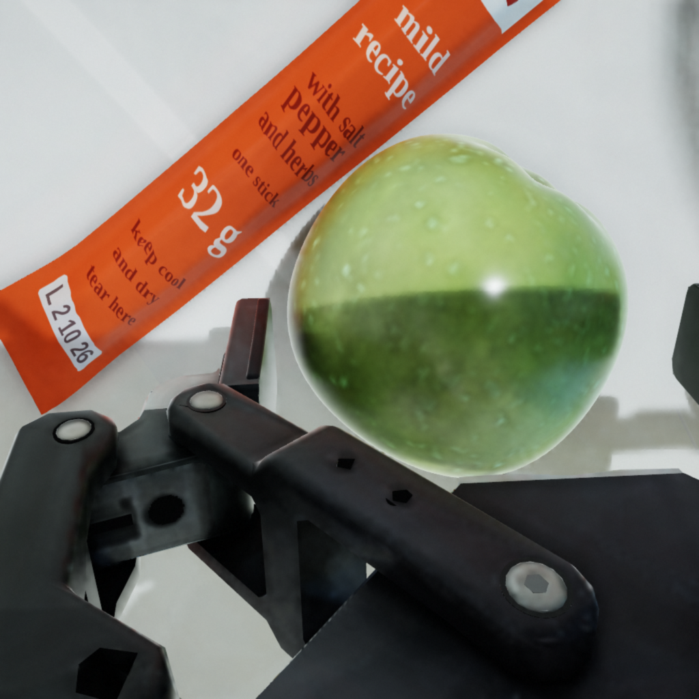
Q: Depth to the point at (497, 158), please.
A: 147 millimetres
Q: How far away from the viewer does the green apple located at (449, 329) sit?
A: 134 millimetres
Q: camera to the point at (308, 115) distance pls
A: 169 millimetres
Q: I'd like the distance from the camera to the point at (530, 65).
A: 183 millimetres
